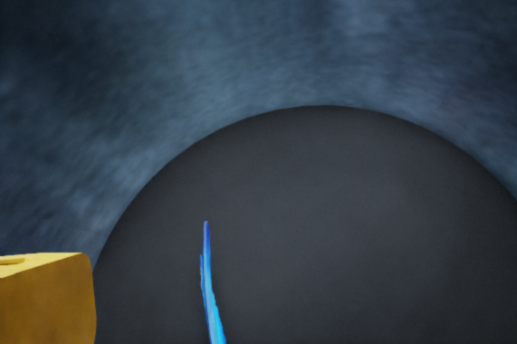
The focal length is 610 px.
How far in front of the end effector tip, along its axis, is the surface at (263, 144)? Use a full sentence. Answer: In the pointing direction, the distance still to close between the jaws and the surface at (263, 144) is 240mm.
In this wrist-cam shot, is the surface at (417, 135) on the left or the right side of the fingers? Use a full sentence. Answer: The lateral correction needed for the surface at (417, 135) is to the right.
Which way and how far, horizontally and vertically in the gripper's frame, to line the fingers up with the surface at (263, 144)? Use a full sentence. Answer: The alignment correction needed for the surface at (263, 144) in gripper coordinates is 23mm to the left and 58mm down.
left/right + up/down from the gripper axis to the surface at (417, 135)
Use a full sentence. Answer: The alignment correction needed for the surface at (417, 135) in the gripper's own frame is 62mm to the right and 54mm down.
